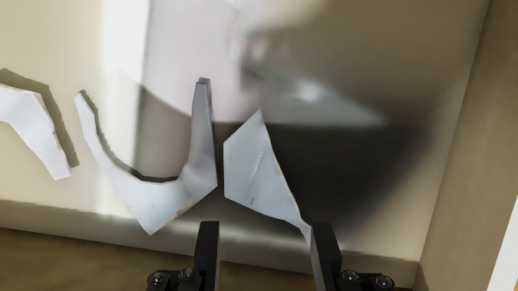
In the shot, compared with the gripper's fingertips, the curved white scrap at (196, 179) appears higher.
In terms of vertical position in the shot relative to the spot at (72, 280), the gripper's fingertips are further up.
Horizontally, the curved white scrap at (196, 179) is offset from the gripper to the left.
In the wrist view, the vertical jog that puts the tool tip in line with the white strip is 0.001 m up.
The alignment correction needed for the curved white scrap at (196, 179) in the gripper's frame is 0.037 m to the left and 0.035 m down.
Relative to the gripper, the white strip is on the left.
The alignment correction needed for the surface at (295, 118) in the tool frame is 0.022 m to the right and 0.003 m up.
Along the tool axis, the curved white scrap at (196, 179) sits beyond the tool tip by 0.098 m.
